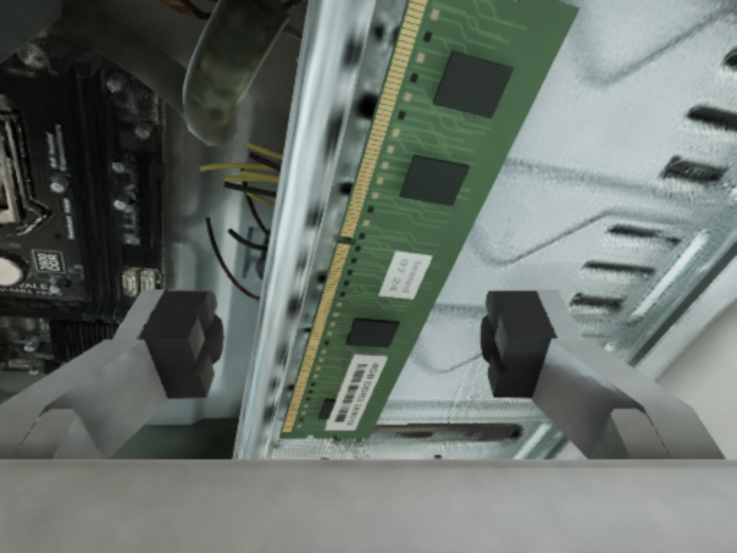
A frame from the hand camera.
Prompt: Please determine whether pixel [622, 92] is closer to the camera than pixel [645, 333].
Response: Yes.

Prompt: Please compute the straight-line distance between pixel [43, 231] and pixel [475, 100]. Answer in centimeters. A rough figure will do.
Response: approx 26 cm

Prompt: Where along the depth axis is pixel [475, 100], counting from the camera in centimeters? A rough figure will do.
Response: Close to 9 cm.

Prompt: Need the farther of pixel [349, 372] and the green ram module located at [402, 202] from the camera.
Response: I'd go with pixel [349, 372].

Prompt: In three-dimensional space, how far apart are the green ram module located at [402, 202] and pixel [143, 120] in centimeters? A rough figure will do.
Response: I get 19 cm.

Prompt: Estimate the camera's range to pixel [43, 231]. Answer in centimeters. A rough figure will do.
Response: The depth is 26 cm.

